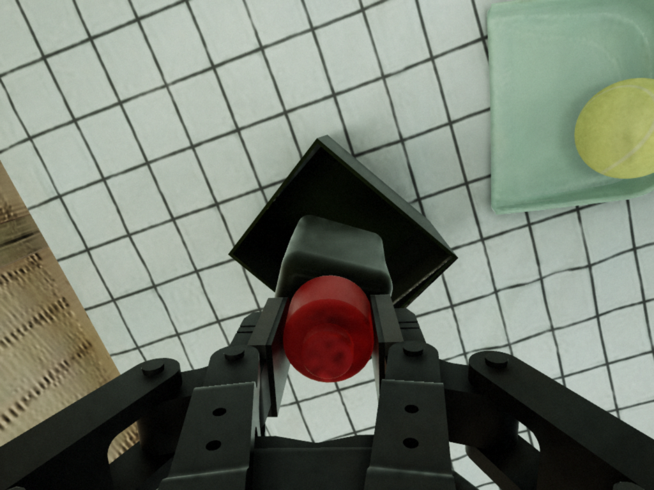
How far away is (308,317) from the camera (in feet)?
0.435

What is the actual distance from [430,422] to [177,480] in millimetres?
41

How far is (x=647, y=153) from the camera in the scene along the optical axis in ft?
0.900

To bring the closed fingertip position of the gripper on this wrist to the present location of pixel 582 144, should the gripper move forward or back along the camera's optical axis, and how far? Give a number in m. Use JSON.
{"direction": "forward", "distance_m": 0.147}

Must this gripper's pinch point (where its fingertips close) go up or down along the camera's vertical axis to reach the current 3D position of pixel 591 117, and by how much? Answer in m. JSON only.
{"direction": "up", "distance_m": 0.109}

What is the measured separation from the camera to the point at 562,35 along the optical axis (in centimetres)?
31.3

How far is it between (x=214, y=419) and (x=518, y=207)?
1.008 ft

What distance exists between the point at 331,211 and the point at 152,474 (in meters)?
0.266

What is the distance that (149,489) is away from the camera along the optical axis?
10.2 centimetres

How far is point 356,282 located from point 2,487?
0.106 m

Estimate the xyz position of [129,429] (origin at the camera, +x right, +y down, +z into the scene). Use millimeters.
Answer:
(-258, 243, 598)

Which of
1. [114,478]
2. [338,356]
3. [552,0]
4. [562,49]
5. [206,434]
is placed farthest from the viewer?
[562,49]

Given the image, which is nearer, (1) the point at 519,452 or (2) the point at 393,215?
(1) the point at 519,452

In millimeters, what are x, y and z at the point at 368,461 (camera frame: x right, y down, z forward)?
(7, 37, 78)

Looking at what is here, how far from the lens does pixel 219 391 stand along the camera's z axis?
0.090 metres

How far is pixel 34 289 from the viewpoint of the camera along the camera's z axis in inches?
23.63

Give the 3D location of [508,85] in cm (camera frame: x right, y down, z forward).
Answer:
(12.8, -11.3, 32.2)

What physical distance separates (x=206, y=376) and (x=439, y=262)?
0.179 m

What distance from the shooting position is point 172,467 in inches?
2.76

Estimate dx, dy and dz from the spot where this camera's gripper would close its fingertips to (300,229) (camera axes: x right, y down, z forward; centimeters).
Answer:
(-1.2, -3.5, 3.8)

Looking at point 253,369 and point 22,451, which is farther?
point 253,369

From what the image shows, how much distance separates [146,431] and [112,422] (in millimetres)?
17

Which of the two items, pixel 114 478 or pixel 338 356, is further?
pixel 338 356

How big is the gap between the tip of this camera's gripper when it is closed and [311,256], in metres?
0.027

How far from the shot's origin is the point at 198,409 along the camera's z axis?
84 millimetres

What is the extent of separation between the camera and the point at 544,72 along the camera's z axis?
31.9cm

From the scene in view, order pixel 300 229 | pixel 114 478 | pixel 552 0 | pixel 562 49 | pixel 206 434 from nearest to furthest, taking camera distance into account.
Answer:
pixel 206 434
pixel 114 478
pixel 300 229
pixel 552 0
pixel 562 49
